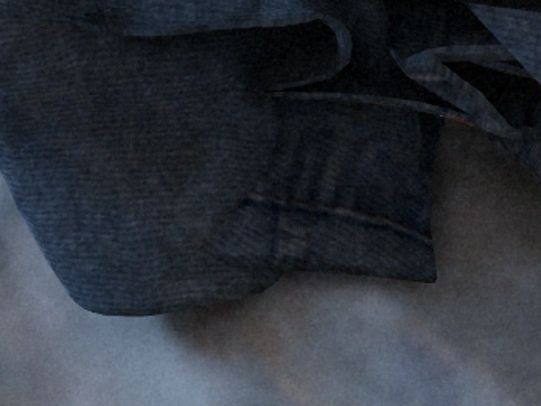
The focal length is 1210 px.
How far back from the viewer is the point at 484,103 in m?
0.359

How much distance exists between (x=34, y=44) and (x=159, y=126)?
4.6cm

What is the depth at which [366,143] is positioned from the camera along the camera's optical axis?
0.386 metres

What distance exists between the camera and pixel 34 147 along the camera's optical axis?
14.82 inches

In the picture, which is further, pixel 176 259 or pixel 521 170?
pixel 521 170

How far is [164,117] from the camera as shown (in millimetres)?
377

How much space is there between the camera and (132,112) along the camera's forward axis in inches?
14.81

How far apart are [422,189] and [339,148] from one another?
0.099 ft

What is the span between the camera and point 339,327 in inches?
15.25

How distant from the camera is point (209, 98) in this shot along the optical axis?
378 mm

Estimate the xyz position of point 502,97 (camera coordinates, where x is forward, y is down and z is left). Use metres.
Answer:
(0.368, -0.032, -0.071)

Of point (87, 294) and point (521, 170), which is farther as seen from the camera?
point (521, 170)

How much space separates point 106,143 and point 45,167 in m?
0.020

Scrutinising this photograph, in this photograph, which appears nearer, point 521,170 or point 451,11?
point 451,11

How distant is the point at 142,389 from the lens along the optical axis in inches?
15.95

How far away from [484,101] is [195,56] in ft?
0.295

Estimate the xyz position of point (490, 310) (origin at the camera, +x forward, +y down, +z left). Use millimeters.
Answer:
(385, 34, -70)

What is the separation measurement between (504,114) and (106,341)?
15.7 cm

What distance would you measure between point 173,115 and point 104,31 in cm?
3.5

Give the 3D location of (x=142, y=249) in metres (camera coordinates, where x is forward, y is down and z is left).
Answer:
(0.379, 0.015, 0.040)

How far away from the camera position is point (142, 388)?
40.5 centimetres
